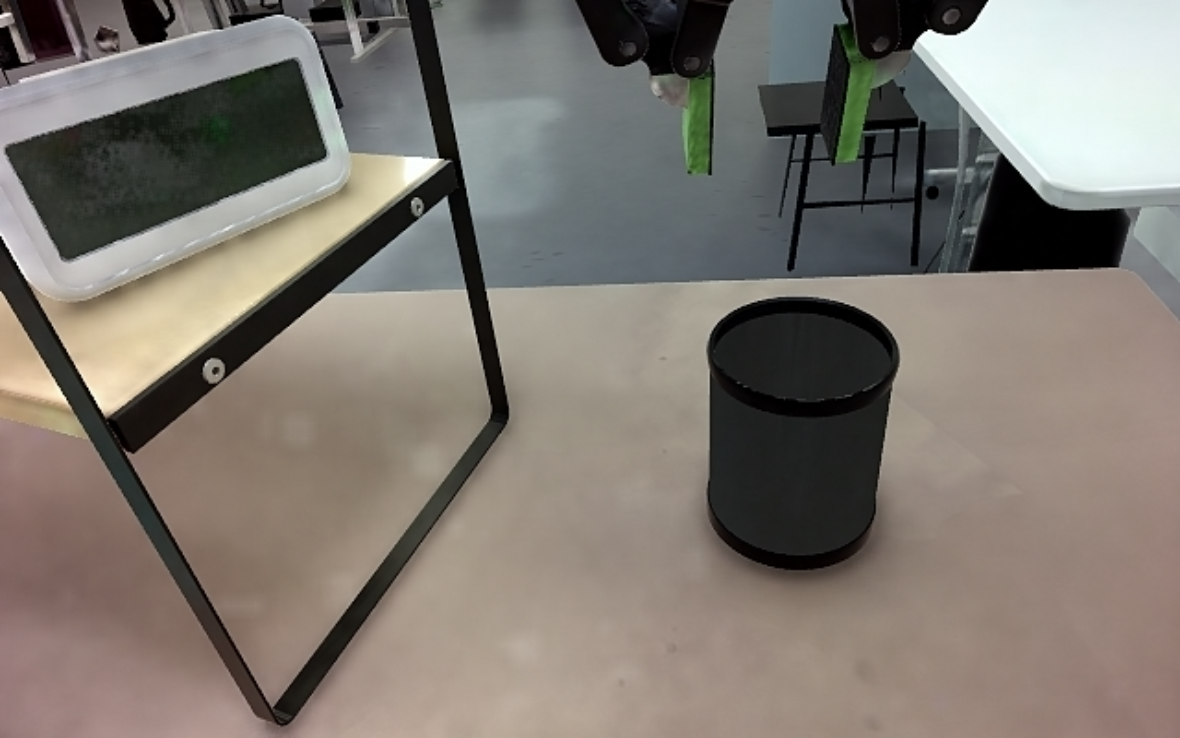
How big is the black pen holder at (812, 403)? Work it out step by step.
Actual size ≈ 12.4 cm
Opposite edges: (802, 297), (802, 570)
Size in the image = 570 − 297 = 273 px
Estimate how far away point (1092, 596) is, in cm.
34.5
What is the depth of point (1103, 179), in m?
0.69
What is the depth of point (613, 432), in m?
0.46
